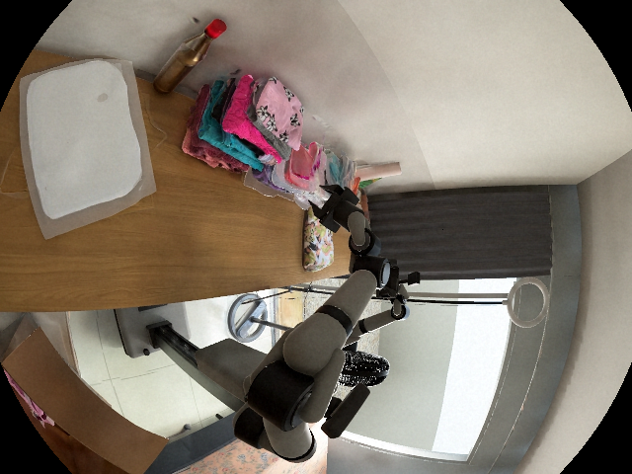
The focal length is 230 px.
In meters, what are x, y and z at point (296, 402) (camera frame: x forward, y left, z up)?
(0.224, 0.022, -0.191)

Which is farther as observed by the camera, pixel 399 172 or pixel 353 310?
pixel 399 172

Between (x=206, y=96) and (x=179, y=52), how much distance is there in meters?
0.149

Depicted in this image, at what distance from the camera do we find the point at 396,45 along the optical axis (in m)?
0.329

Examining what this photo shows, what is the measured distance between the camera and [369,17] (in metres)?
0.266

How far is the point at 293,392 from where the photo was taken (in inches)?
9.02

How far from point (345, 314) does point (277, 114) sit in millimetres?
414

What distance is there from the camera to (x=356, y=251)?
1.505ft

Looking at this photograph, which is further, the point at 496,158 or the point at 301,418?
the point at 496,158

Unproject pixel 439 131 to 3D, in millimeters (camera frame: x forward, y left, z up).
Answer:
(661, -420, 356)

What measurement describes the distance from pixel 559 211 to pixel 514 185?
384 mm

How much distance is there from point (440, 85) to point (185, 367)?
1.344m

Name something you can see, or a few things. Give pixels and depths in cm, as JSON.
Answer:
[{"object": "brown bottle", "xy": [186, 54], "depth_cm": 28.2}]

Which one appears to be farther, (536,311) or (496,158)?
(536,311)

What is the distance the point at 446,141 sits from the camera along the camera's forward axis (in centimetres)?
72.5

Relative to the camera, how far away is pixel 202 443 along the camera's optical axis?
3.539 feet

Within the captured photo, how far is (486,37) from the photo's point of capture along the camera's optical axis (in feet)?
0.779

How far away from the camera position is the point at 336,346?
0.927 ft
